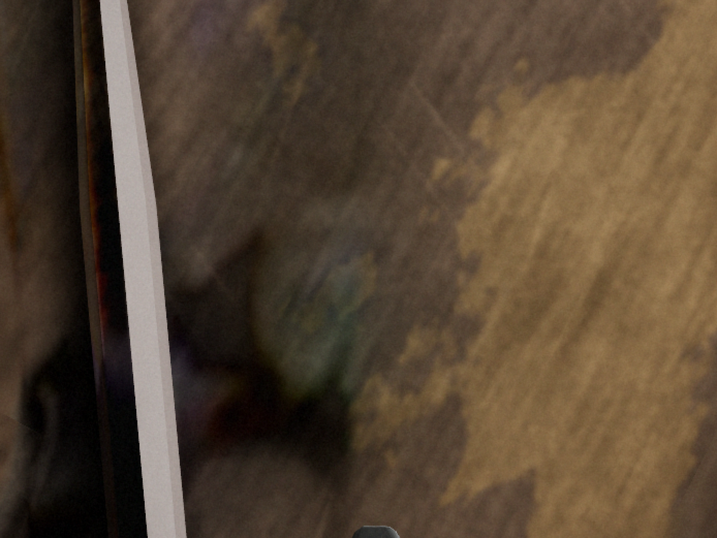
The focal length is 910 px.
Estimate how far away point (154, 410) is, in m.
0.155
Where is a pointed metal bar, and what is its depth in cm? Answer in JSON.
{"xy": [131, 481], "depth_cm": 15.3}
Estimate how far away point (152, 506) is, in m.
0.153
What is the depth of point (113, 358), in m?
0.154
